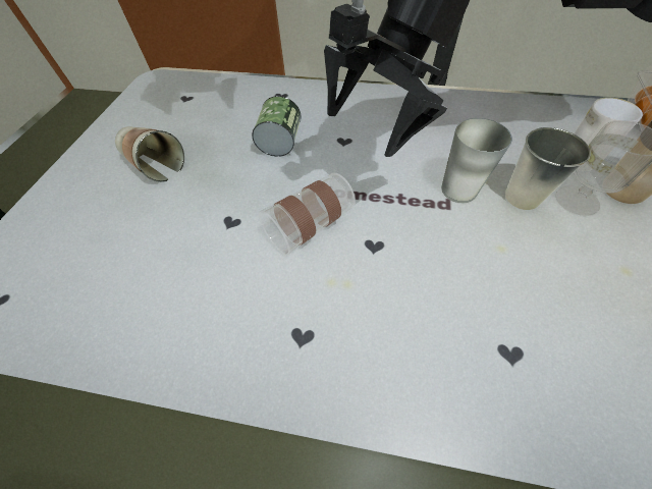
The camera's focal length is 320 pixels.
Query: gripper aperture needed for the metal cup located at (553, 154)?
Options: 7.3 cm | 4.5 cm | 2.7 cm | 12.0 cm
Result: 7.3 cm
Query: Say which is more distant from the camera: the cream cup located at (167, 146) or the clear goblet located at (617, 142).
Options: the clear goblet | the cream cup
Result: the cream cup
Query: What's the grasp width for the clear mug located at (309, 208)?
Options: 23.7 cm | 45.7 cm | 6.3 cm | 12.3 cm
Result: 6.3 cm
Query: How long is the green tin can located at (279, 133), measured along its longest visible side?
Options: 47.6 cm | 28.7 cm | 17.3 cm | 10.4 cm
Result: 10.4 cm
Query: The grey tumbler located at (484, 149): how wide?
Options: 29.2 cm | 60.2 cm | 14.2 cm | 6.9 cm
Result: 6.9 cm
